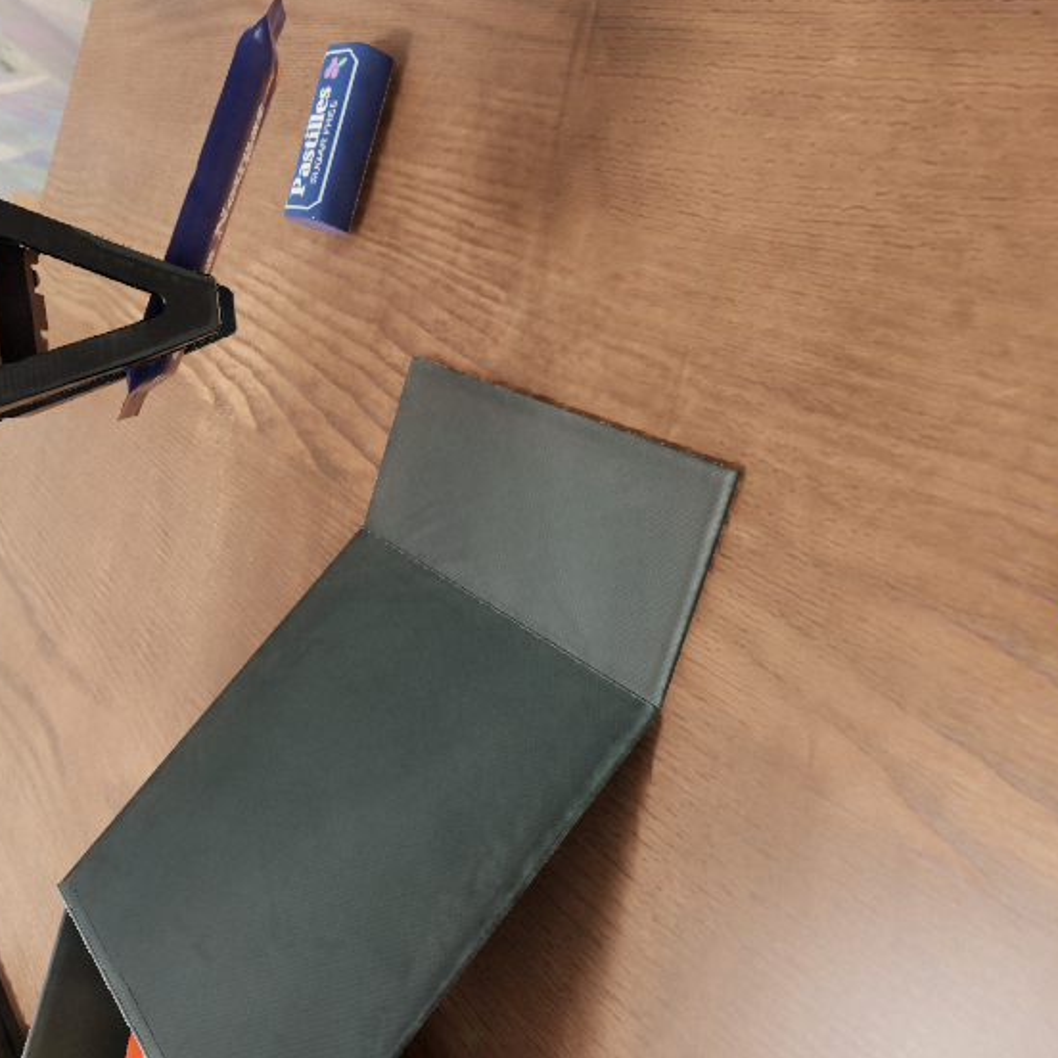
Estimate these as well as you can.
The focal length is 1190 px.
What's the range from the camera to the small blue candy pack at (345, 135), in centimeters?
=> 52.1 cm
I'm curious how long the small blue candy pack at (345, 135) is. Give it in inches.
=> 3.2 in
